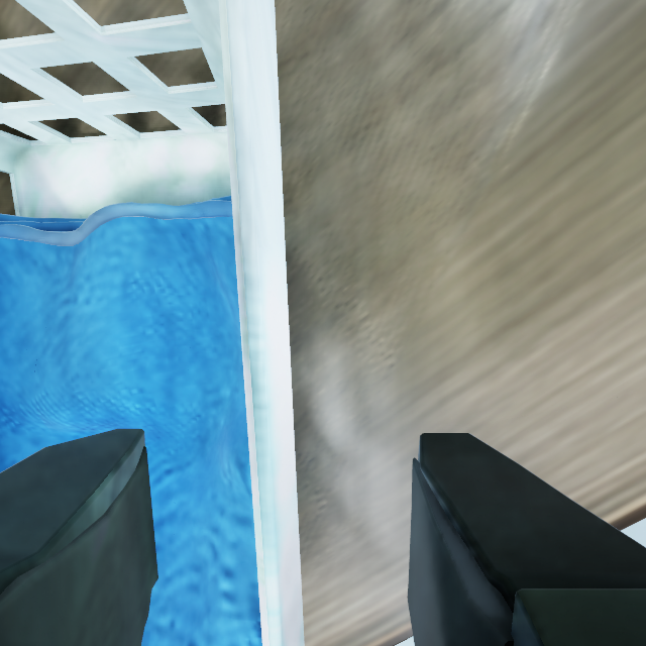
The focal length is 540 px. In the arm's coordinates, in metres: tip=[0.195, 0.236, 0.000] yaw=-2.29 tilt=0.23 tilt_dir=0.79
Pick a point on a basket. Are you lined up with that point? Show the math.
Basket: at (205, 152)
Spot straight below the gripper: (345, 372)
Error right in the picture ≈ -0.029 m
Error up in the picture ≈ 0.045 m
Picture right, in the arm's axes = (cos(yaw), sin(yaw)) = (cos(-2.29), sin(-2.29)) = (-0.659, -0.752)
Picture up, in the arm's axes = (-sin(yaw), cos(yaw)) = (0.752, -0.659)
Move = error right × picture right + error up × picture up = -0.029 × (-0.659, -0.752) + 0.045 × (0.752, -0.659) = (0.053, -0.008) m
New position = tip + move = (0.195, 0.236) + (0.053, -0.008) = (0.248, 0.228) m
Length of the move = √(0.053² + (-0.008)²) = 0.054 m
Lined up (within 0.02 m)? 0.054 ≥ 0.02, so no
